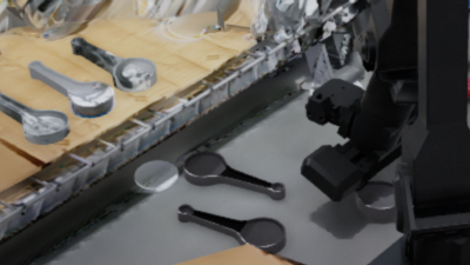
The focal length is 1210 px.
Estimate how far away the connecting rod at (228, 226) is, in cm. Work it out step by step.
Real span: about 14.2 cm
Edge pixels: (177, 216), (286, 238)
Span in pixels = sqrt((286 - 177)^2 + (238 - 216)^2) = 111 px
Distance = focal length * real span / span in pixels = 1210 * 14.2 / 111 = 154.8 cm
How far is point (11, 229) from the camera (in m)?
1.36
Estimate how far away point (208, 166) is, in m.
1.56
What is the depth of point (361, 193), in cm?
147.1
